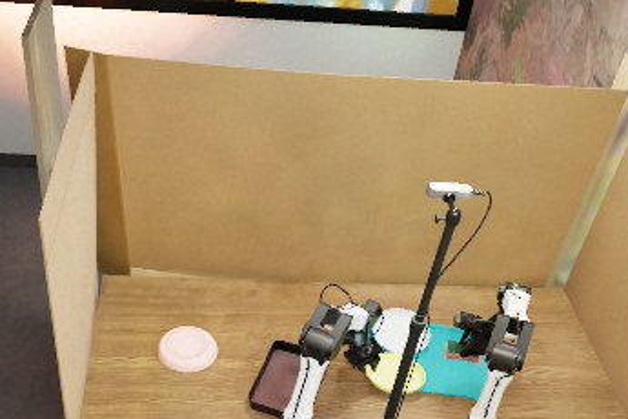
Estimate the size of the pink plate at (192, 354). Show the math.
True span ≈ 18.5 cm
Edges: (156, 348), (217, 348)
Apparent span = 217 - 156 = 61 px
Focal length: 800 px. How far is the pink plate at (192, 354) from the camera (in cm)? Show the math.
Distance = focal length * true span / apparent span = 800 * 18.5 / 61 = 242.6 cm
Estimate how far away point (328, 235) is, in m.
2.611
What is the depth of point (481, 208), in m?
2.572
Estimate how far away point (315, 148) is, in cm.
238.9
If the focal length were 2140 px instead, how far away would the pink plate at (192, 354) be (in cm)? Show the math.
Distance = focal length * true span / apparent span = 2140 * 18.5 / 61 = 649.0 cm
